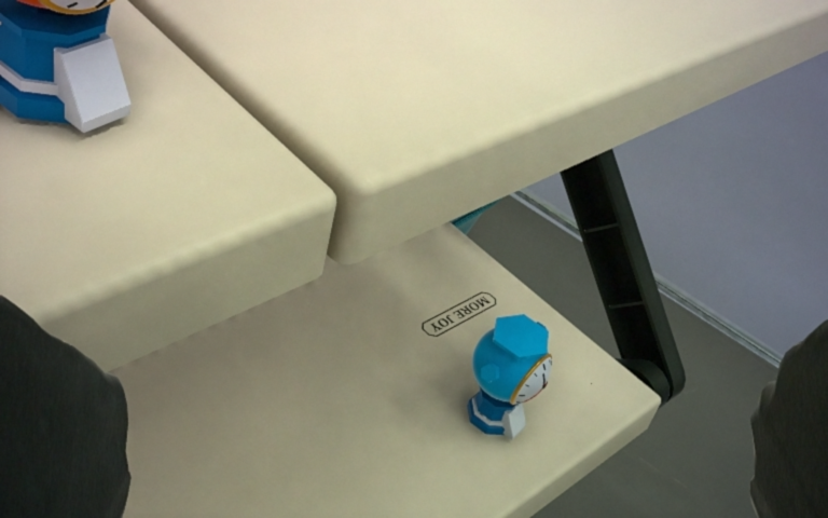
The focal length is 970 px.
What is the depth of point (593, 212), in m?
0.456
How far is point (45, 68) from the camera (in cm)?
15.1
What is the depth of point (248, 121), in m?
0.168
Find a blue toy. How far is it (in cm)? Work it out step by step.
Location: (508, 353)
Edges: (472, 366), (547, 383)
Size in pixels = sqrt((547 - 472)^2 + (383 - 366)^2) = 77 px
True size: about 2.9 cm
Distance = focal length * true size / size in pixels = 970 * 2.9 / 77 = 36.5 cm
